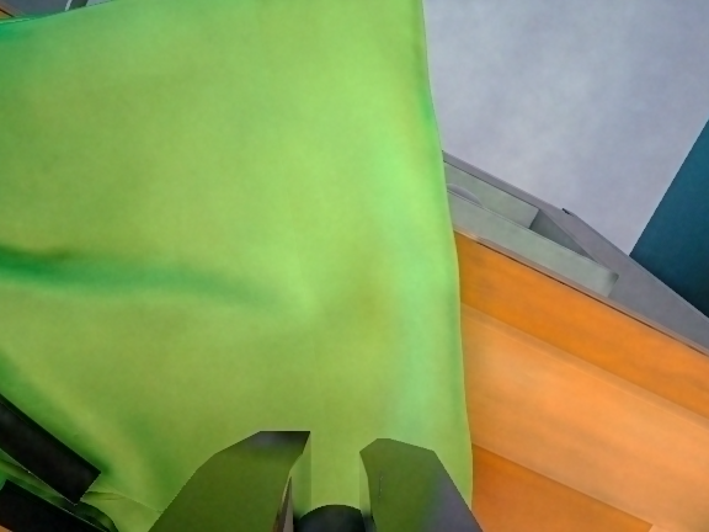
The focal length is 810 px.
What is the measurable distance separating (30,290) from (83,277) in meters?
0.01

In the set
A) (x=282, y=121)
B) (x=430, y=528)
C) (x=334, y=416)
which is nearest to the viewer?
(x=430, y=528)

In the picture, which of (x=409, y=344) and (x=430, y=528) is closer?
(x=430, y=528)

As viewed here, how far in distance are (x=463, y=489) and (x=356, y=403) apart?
3.3cm

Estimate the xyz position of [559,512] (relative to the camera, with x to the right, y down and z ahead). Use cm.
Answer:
(5.4, 6.5, 21.2)

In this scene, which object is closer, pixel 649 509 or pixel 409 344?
pixel 409 344

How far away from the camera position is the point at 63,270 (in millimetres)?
186

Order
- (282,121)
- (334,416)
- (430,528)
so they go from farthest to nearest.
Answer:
(334,416) > (282,121) > (430,528)

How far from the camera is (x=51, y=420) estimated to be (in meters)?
0.20

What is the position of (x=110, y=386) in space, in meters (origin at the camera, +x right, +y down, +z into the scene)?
(-0.058, 0.028, 0.193)

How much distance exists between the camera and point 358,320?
19.1cm

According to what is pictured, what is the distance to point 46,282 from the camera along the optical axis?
0.18m

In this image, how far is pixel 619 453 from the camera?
20.7 cm

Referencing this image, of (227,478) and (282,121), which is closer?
(227,478)

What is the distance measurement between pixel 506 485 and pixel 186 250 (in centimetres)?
10.2

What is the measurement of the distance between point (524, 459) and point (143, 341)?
0.329ft

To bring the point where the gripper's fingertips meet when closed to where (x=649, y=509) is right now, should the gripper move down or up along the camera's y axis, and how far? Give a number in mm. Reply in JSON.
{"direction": "down", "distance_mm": 22}

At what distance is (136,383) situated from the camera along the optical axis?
0.19 metres

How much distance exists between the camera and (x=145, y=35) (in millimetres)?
173

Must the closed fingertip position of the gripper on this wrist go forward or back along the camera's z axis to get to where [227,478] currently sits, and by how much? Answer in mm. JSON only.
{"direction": "back", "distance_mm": 20}

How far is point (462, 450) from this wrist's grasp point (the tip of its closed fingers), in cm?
5.4

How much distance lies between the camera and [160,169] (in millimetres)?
183

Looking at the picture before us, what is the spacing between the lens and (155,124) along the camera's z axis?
180 mm

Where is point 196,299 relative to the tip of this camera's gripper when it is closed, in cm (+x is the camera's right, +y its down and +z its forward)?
(-3.3, -3.4, 4.0)

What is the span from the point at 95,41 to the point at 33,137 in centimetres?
2.6

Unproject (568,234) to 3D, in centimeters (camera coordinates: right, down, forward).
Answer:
(9.6, -1.4, 36.0)
